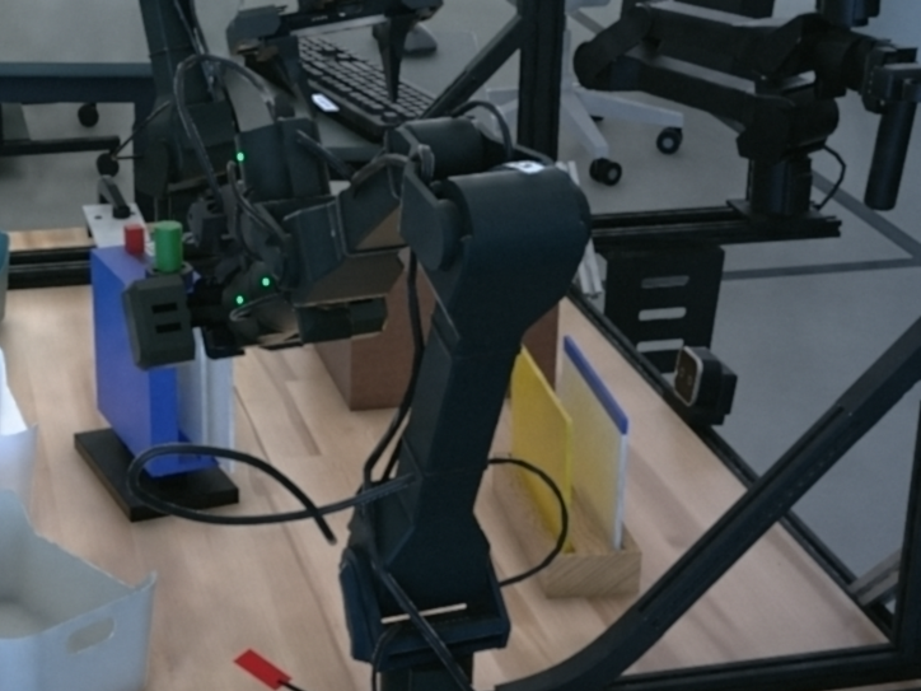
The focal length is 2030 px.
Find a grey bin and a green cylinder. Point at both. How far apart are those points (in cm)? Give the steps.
Grey bin: pixel (87, 643), depth ≈ 138.3 cm
Green cylinder: pixel (169, 244), depth ≈ 151.8 cm
Offset across the image ≈ 28.3 cm
Depth offset = 151.8 − 138.3 = 13.5 cm
Straight-line distance = √(offset across the image² + depth offset²) = √(28.3² + 13.5²) = 31.4 cm
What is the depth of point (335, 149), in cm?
235.3
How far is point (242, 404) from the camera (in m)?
1.769
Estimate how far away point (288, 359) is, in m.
1.863
